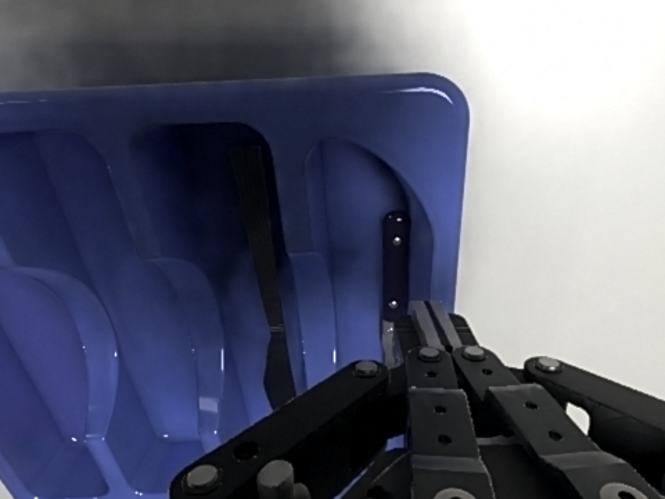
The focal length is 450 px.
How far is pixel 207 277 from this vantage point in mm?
255

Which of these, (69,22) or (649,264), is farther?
(649,264)

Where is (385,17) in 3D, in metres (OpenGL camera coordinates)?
(0.025, 0.099, -0.203)

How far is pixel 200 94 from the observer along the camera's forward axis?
17.8cm

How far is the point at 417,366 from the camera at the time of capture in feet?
0.38

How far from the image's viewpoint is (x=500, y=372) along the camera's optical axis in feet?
0.36

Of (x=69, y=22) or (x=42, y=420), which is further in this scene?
(x=42, y=420)

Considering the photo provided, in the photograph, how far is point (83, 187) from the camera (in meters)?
0.24

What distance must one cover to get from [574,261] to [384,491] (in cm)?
22.3

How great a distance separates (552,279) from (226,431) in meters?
0.22

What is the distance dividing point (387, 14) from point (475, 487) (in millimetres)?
193

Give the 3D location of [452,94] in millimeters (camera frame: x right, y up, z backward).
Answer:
(47, 57, -172)

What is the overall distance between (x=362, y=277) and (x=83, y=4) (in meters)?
0.18

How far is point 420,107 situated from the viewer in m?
0.17

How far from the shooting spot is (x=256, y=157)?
0.23 m

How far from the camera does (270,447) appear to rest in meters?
0.09
